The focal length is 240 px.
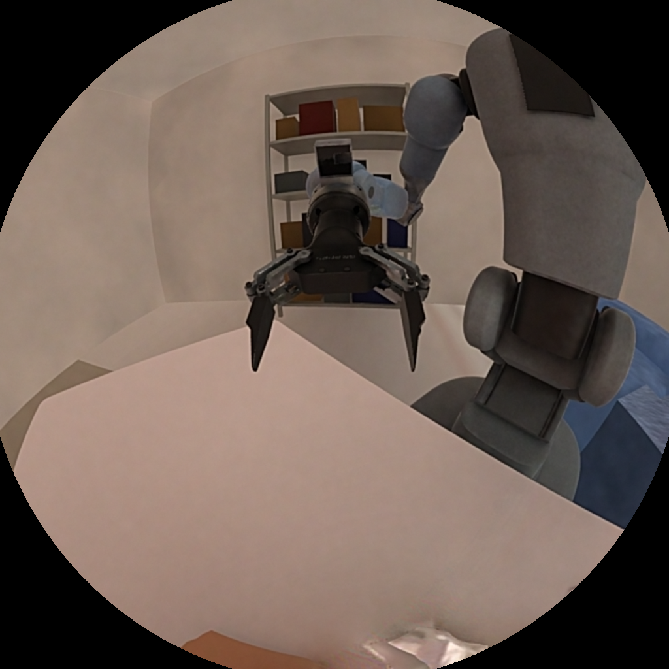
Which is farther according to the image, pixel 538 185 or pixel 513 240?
pixel 513 240

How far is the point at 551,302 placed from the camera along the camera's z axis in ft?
0.682

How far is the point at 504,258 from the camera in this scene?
242 millimetres

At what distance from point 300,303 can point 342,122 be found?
1.408 m

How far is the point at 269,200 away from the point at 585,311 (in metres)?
1.767

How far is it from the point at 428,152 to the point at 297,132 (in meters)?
1.580

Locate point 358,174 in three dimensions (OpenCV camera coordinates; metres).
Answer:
(0.032, -0.215, 0.272)

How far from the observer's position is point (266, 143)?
4.193 ft

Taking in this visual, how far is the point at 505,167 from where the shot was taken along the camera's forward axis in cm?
18.1

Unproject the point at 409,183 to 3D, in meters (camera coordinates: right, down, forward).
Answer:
(0.174, -0.351, 0.465)

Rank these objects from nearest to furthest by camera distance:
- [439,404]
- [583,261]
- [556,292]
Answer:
1. [583,261]
2. [556,292]
3. [439,404]

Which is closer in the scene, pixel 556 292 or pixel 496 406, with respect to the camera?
pixel 556 292

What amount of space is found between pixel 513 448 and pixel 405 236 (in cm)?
150.7

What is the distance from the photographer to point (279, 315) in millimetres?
1878

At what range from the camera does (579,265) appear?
0.486 ft

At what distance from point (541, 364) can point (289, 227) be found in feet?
5.685

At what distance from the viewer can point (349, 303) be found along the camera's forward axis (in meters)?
1.789

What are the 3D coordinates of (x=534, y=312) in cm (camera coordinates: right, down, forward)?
(25.5, -2.8, 23.3)

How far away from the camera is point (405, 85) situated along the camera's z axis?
95.5 centimetres

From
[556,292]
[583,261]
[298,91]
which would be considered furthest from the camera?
[298,91]

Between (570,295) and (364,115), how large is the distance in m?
1.809

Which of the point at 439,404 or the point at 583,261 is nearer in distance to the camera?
the point at 583,261

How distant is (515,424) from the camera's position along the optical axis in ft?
1.282
